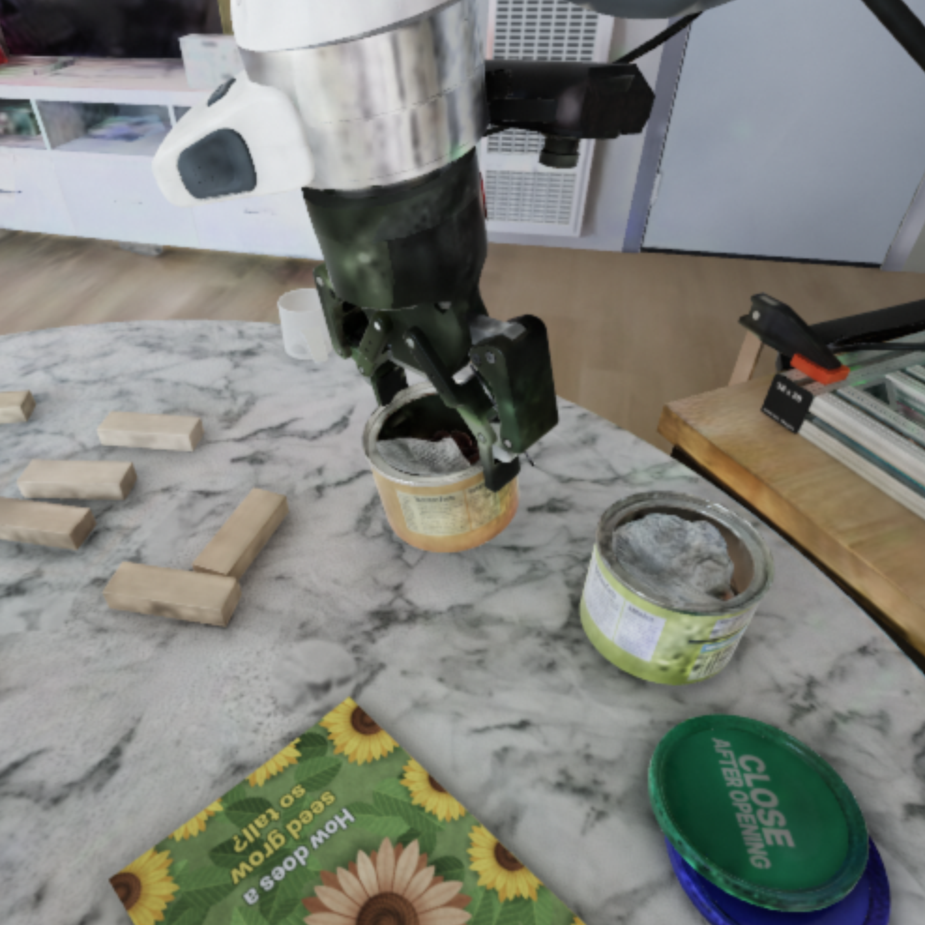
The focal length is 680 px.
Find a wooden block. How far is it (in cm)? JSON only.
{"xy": [128, 594], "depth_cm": 39.3}
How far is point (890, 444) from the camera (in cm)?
48.5
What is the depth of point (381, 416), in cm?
39.9
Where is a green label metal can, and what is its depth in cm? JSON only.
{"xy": [648, 615], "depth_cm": 32.7}
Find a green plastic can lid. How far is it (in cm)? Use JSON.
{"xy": [714, 802], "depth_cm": 29.9}
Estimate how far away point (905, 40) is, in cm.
68.5
